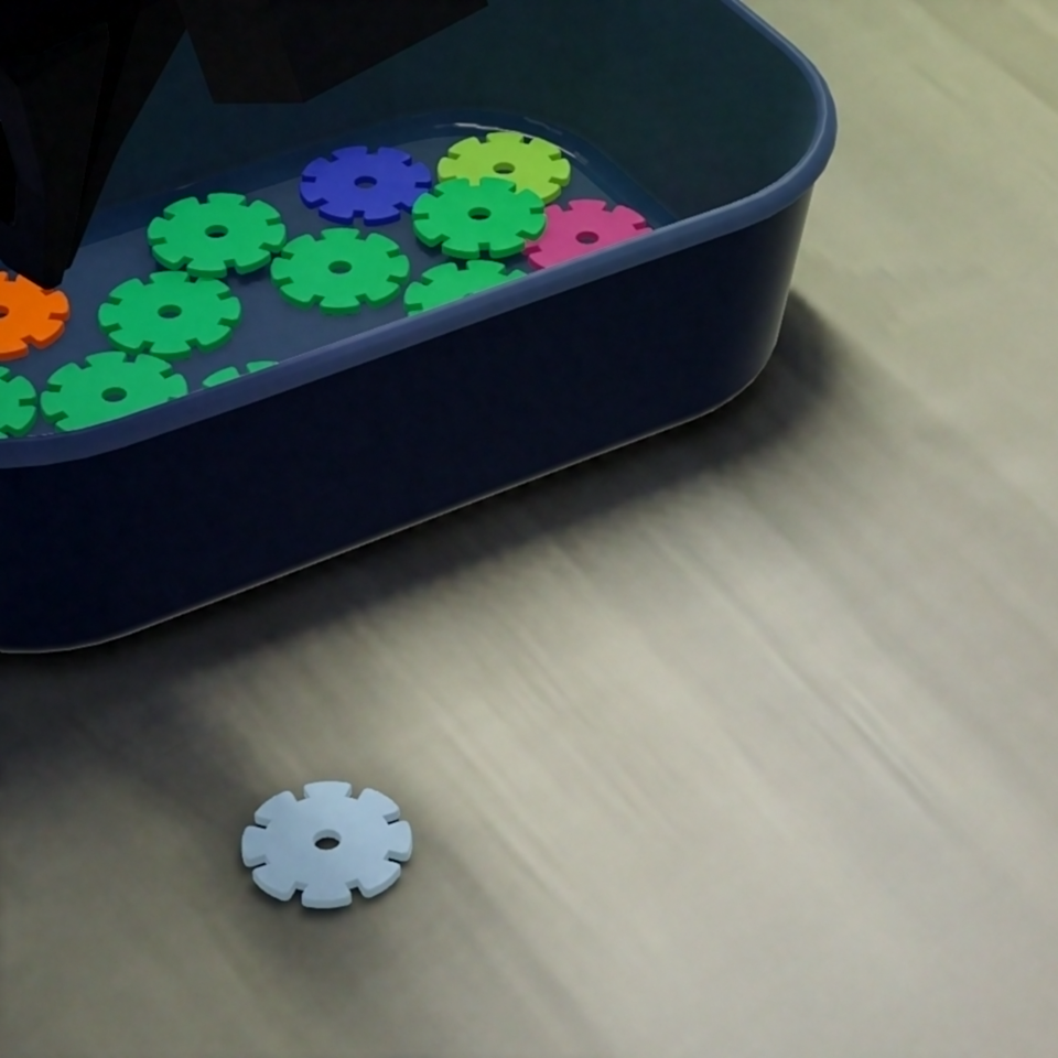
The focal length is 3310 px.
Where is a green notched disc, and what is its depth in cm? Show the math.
Location: (443, 213)
Opposite edges: (415, 220), (544, 214)
Apparent size = √((544 − 415)² + (220 − 214)²) = 129 px
Real size ≈ 3.2 cm
Depth = focal length × real size / apparent size = 3310 × 3.2 / 129 = 82.1 cm
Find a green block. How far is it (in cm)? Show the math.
Location: (163, 335)
Opposite edges: (98, 315), (241, 315)
Apparent size = 241 − 98 = 143 px
Real size ≈ 3.3 cm
Depth = focal length × real size / apparent size = 3310 × 3.3 / 143 = 76.4 cm
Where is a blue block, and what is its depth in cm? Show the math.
Location: (386, 171)
Opposite edges: (298, 186), (431, 186)
Apparent size = 431 − 298 = 133 px
Real size ≈ 3.3 cm
Depth = focal length × real size / apparent size = 3310 × 3.3 / 133 = 82.1 cm
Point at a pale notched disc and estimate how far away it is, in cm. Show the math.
Location: (297, 852)
Opposite edges: (266, 864), (401, 821)
Apparent size = √((401 − 266)² + (864 − 821)²) = 142 px
Real size ≈ 2.8 cm
Depth = focal length × real size / apparent size = 3310 × 2.8 / 142 = 65.3 cm
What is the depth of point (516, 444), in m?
0.72
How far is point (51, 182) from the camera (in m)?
0.61
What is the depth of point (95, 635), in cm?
68.3
